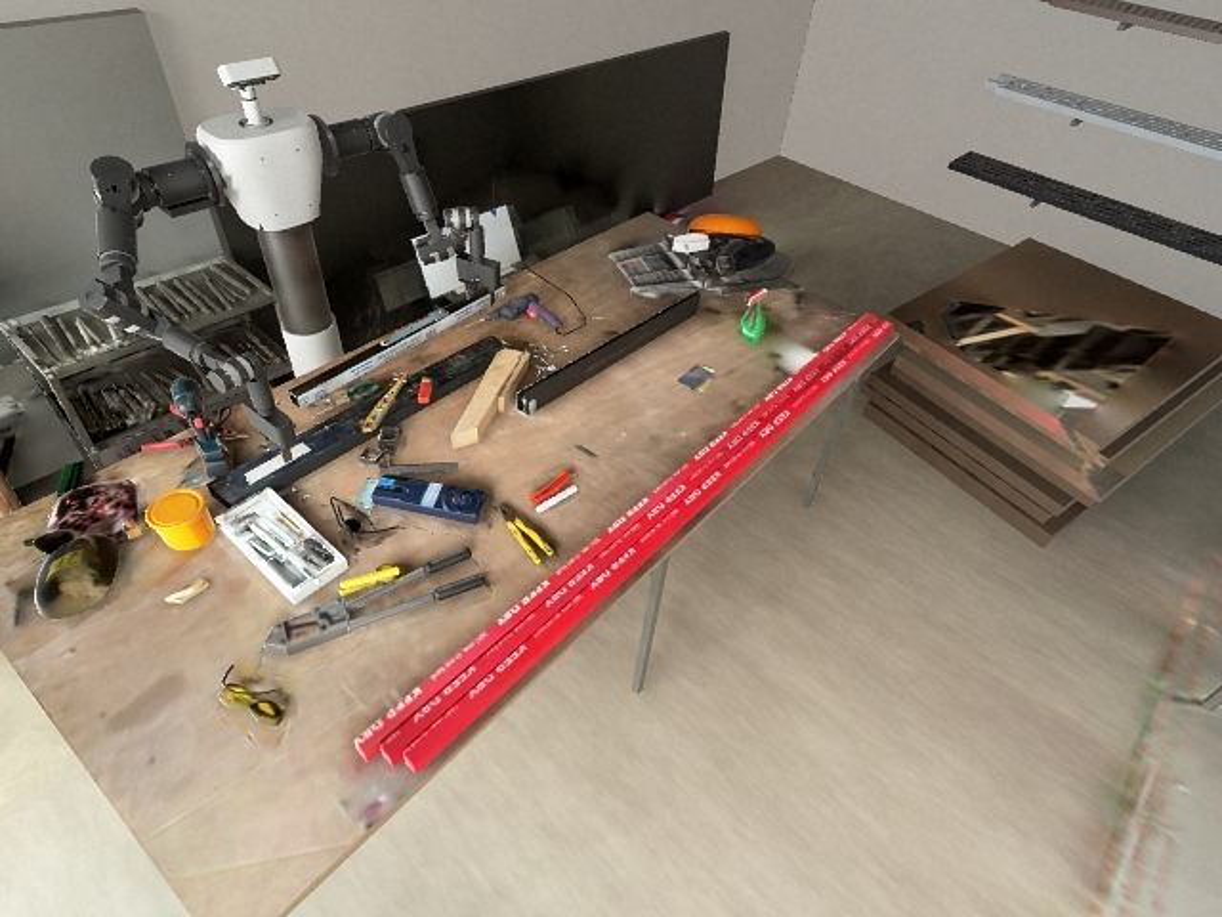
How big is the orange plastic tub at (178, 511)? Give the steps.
Physical size ≈ 15.1 cm
Edge pixels: (166, 491), (194, 548)
Size in the image = √((194 − 166)² + (548 − 491)²) = 64 px
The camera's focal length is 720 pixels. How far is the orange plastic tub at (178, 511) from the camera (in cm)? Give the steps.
Distance = focal length × physical size ÷ size in the image = 720 × 15.1 ÷ 64 = 169.9 cm
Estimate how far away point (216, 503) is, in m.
1.827
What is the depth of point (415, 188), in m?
2.335
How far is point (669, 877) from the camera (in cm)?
207.5
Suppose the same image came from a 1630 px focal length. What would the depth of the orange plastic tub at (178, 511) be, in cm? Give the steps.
Distance = focal length × physical size ÷ size in the image = 1630 × 15.1 ÷ 64 = 384.6 cm
